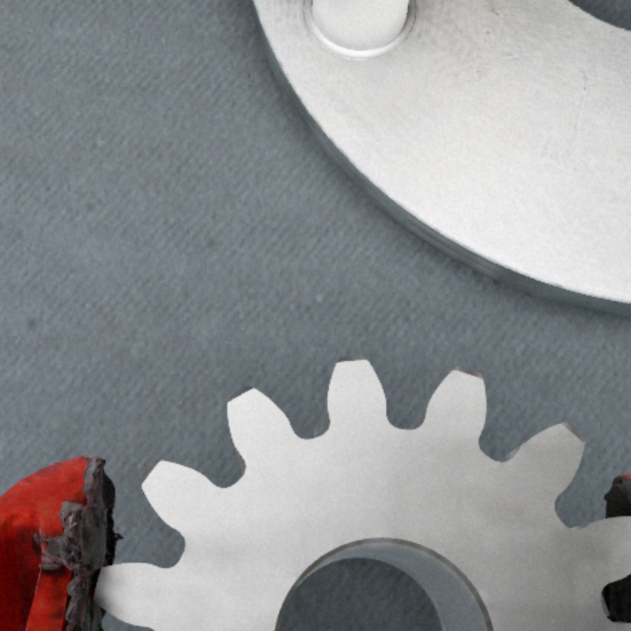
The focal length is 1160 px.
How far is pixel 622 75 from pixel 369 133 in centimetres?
4.0

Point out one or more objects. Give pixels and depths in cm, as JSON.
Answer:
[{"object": "silver planetary gear", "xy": [501, 630], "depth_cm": 8.2}]

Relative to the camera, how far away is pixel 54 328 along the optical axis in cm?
17.6

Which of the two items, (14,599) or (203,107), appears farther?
(203,107)

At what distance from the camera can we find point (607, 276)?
171 millimetres

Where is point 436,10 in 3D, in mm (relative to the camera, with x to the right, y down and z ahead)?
(19, -47, 182)

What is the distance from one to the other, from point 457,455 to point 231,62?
117mm

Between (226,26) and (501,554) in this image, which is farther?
(226,26)

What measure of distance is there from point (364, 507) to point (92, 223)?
0.352 feet

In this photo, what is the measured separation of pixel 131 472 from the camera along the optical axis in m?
0.170

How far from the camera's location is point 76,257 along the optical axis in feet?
0.586

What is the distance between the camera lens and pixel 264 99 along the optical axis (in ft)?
0.611

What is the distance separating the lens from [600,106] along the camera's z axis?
7.02 inches

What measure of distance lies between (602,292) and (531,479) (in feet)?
0.299

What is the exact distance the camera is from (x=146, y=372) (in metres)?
0.174

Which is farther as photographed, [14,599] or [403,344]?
[403,344]

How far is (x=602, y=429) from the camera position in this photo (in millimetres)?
174

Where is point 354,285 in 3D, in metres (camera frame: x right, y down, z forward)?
(0.006, -0.005, 0.179)
